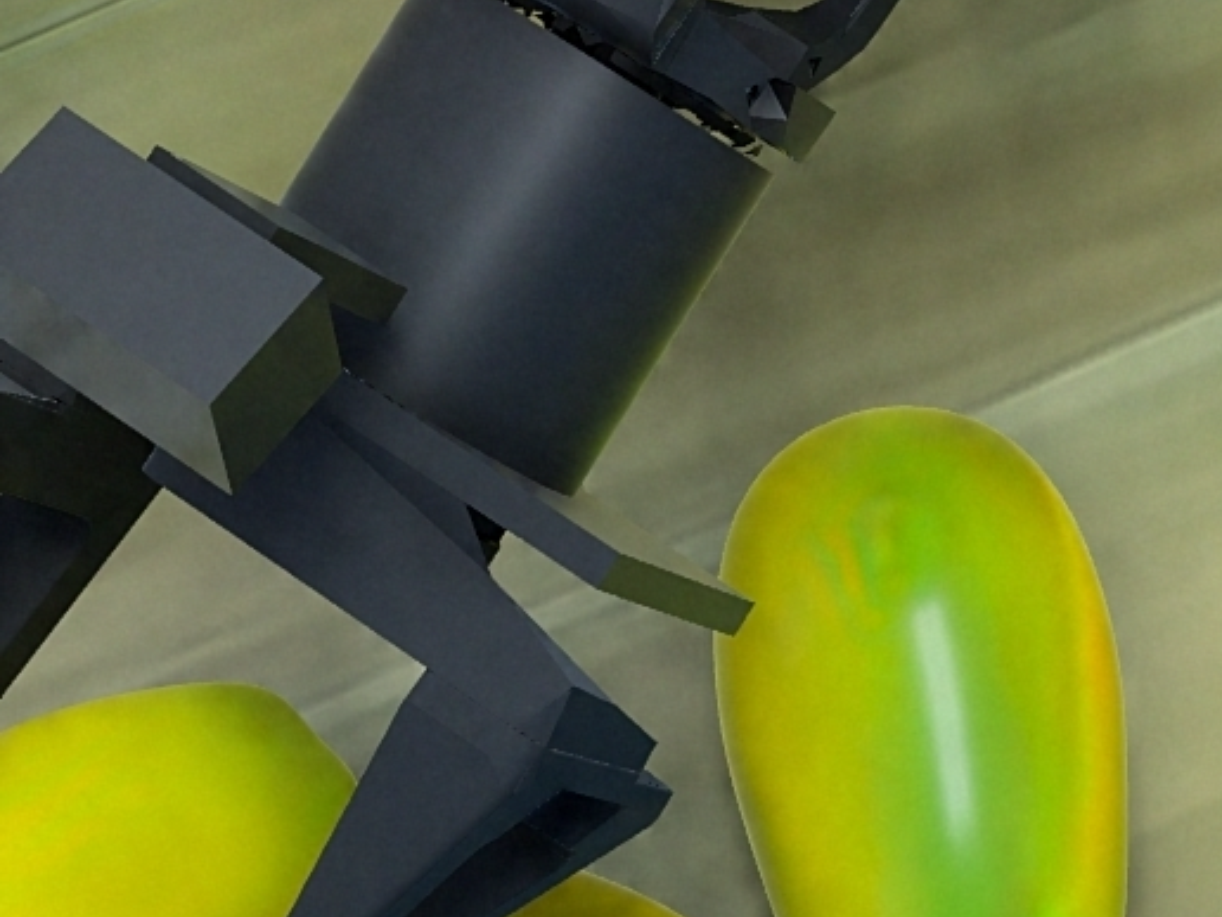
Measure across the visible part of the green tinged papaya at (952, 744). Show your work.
Actual size ≈ 6.4 cm
Edge pixels: (736, 791), (1124, 707)
Size in pixels = sqrt((1124 - 736)^2 + (791 - 707)^2) = 397 px
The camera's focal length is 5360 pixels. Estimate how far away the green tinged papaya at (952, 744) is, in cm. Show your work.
Depth = focal length * actual size / size in pixels = 5360 * 6.4 / 397 = 86.4 cm
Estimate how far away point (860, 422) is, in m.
0.87
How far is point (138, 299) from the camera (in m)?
0.66
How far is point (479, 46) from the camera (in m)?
0.73
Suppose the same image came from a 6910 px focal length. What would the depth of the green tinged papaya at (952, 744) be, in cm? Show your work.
Depth = focal length * actual size / size in pixels = 6910 * 6.4 / 397 = 111.4 cm
